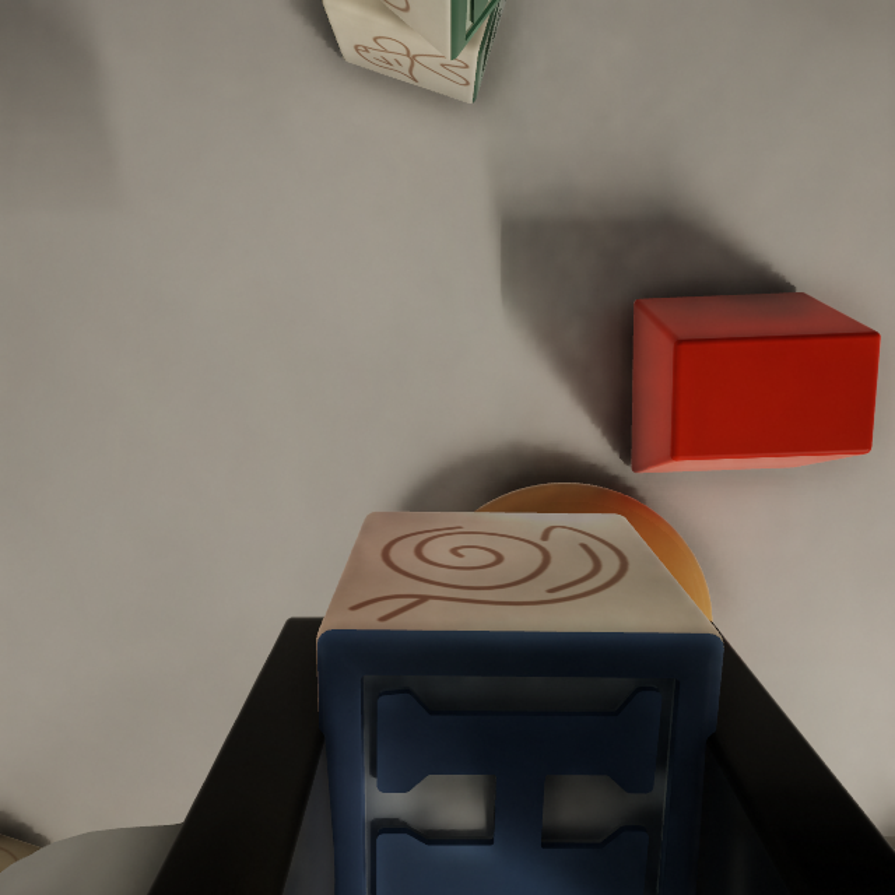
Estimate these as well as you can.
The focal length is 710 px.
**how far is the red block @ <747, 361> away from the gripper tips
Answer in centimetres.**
approx. 9.1 cm

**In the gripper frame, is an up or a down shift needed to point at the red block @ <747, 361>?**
up

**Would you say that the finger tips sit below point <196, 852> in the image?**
no

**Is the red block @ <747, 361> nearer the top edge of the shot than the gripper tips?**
yes

